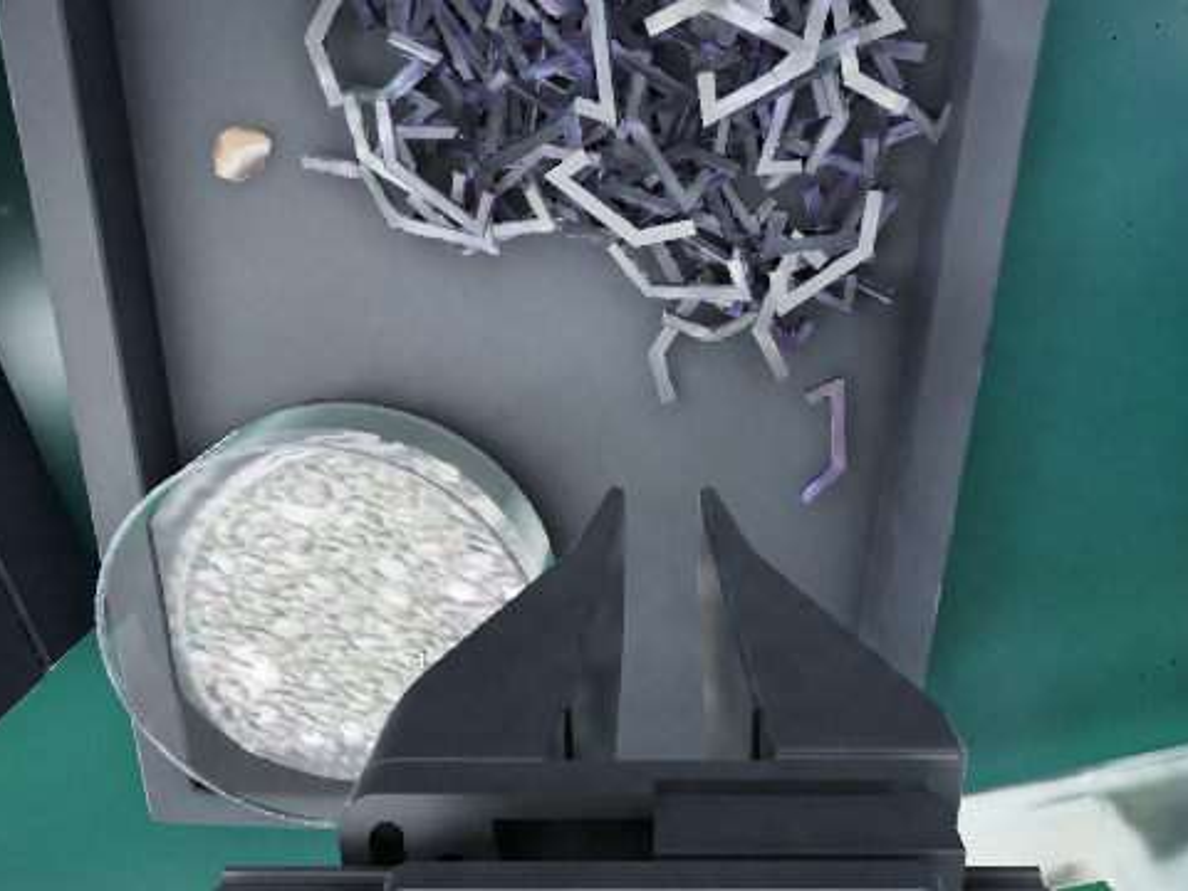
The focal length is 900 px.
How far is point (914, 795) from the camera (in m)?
0.090
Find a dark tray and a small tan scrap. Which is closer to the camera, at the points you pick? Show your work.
Dark tray: pixel (1, 454), depth ≈ 24.0 cm
Small tan scrap: pixel (241, 154), depth ≈ 21.2 cm
Comparison: 21.2 < 24.0
Answer: small tan scrap
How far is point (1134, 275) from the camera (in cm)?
23.8
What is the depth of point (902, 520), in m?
0.228
